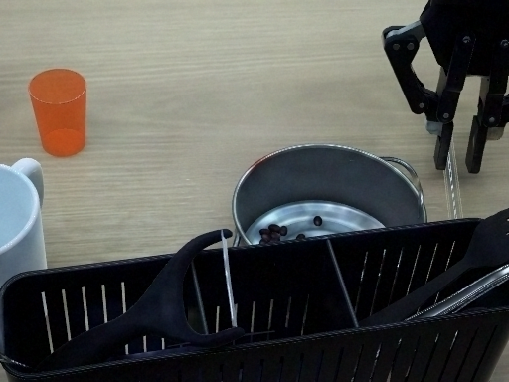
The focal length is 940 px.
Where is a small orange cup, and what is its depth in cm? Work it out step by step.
Location: (66, 120)
Opposite edges: (57, 68), (57, 156)
Span in pixels = 156 - 68 = 88 px
Physical span: about 6.3 cm
Depth = focal length * physical span / span in pixels = 940 * 6.3 / 88 = 67.3 cm
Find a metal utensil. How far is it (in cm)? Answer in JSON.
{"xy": [486, 292], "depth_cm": 46.9}
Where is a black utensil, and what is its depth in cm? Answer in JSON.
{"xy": [174, 326], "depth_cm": 43.6}
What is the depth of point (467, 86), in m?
0.76
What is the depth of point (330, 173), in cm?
63.6
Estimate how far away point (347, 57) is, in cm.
78.4
